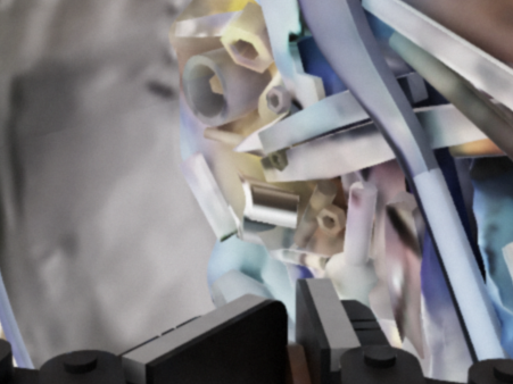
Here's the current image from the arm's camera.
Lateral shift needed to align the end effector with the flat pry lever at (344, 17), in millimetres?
13 millimetres right
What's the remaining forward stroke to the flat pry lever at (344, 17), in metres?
0.059 metres
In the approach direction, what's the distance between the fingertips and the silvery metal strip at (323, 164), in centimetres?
11.3 centimetres
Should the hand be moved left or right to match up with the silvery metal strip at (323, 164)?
Right
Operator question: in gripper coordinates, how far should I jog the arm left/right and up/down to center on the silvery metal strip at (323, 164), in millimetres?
11 millimetres right / 13 millimetres up
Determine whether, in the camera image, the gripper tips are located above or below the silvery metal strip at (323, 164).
Below
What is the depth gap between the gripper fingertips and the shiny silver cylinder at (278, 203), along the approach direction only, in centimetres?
14.9 centimetres
